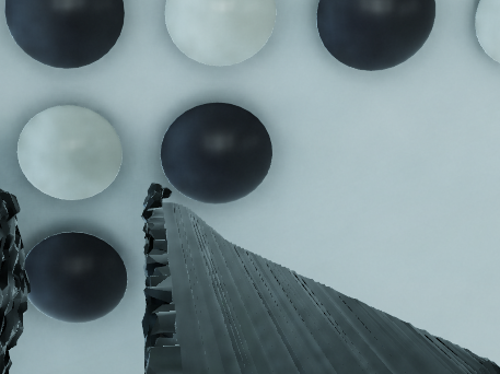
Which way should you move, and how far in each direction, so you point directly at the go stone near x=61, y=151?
left: 0.5 cm, up: 0.7 cm

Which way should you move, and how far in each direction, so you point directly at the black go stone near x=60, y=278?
left: 0.7 cm, down: 1.7 cm

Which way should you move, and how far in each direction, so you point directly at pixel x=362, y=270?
right: 4.6 cm, down: 1.9 cm

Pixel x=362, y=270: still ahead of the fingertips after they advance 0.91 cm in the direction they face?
yep

